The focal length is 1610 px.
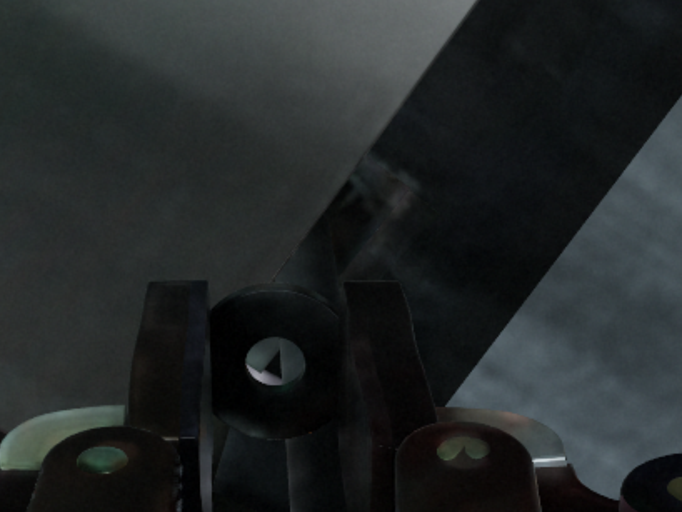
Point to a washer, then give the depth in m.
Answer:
(242, 321), 0.181 m

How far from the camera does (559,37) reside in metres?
1.116

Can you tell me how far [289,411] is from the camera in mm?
185

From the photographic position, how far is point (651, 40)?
1.121m

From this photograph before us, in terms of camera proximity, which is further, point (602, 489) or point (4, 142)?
point (602, 489)

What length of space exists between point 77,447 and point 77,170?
0.119 m

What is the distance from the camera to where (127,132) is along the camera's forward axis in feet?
0.819

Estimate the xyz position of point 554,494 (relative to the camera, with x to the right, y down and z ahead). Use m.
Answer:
(0.019, 0.021, 0.143)

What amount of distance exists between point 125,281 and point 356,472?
0.104 m

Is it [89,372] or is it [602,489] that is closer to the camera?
[89,372]

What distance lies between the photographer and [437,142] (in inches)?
44.76

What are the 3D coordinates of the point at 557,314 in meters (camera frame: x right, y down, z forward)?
(0.158, 0.043, 1.189)

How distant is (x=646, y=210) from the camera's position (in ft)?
3.821

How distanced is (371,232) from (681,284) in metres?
0.239

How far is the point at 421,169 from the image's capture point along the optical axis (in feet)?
3.750

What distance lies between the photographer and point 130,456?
5.38 inches

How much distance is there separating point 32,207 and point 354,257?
87.6 cm
